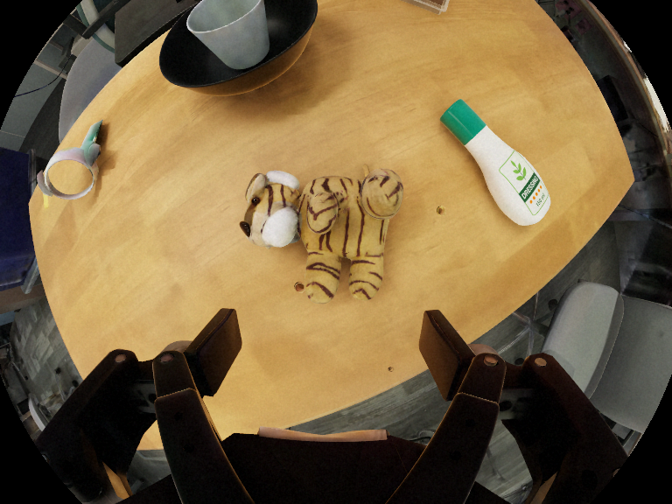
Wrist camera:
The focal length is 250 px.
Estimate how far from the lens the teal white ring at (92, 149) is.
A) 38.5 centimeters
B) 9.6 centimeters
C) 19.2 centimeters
C
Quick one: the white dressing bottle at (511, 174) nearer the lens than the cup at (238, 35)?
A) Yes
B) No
B
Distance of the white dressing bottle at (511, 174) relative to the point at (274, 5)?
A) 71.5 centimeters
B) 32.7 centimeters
B
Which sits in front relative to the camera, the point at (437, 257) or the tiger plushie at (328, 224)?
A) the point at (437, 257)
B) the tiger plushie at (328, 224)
B
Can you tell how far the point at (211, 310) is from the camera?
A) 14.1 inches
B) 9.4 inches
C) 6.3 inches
B
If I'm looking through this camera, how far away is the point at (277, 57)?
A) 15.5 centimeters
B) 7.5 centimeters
A
